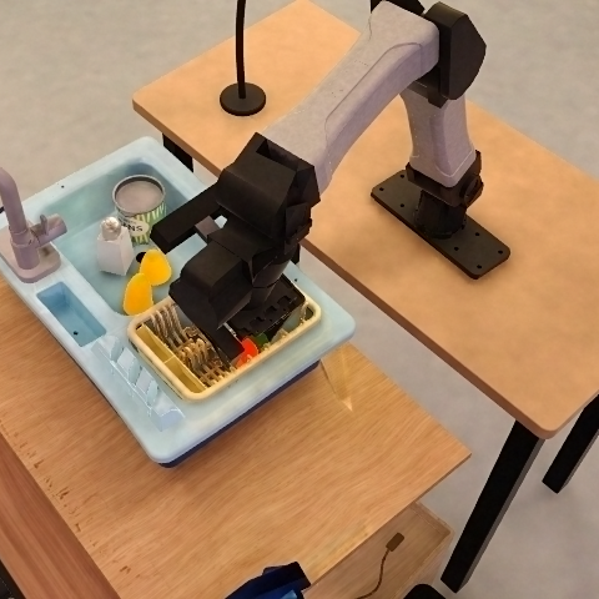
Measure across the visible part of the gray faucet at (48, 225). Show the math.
Physical size ~ 3.6 cm
Edges: (35, 234), (62, 218)
Size in the image = sqrt((62 - 35)**2 + (234 - 218)**2) = 31 px
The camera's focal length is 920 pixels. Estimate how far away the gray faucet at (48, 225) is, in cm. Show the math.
Distance from the camera = focal length * physical size / size in the image = 920 * 3.6 / 31 = 106.8 cm
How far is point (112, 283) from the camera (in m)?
1.119
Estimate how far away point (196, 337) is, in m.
1.065
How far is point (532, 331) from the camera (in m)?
1.147
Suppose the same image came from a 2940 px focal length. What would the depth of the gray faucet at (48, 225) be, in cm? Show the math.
Distance from the camera = focal length * physical size / size in the image = 2940 * 3.6 / 31 = 341.4 cm
